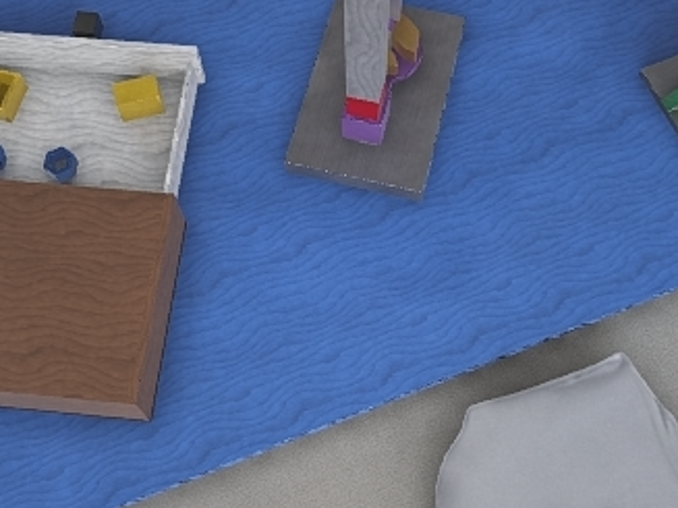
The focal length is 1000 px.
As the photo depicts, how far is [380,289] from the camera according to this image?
2.241ft

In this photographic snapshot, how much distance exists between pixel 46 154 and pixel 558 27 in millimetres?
393

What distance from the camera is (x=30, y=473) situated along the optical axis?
25.30 inches

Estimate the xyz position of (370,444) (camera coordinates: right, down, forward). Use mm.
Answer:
(20, 125, 664)

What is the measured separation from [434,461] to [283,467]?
9.9 cm

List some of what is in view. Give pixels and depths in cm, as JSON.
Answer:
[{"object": "stand", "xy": [359, 139], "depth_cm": 69.5}, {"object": "cabinet", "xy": [94, 318], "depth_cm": 62.5}, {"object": "yellow hollow box", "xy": [1, 92], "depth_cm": 72.8}]

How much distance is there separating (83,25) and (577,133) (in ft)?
1.21

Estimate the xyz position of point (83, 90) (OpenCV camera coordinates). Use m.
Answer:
(-0.188, -0.121, 0.730)

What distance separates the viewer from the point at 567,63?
0.75 meters

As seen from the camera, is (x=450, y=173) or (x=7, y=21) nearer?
(x=450, y=173)

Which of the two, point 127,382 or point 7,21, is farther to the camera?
point 7,21

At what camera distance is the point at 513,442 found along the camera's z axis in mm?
623

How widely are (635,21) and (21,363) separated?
0.51 metres

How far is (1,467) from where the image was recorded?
25.37 inches

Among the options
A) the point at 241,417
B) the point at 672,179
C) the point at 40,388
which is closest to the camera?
the point at 40,388

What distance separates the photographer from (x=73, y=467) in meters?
0.64

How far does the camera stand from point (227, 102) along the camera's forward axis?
29.10 inches

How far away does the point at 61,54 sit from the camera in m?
0.72
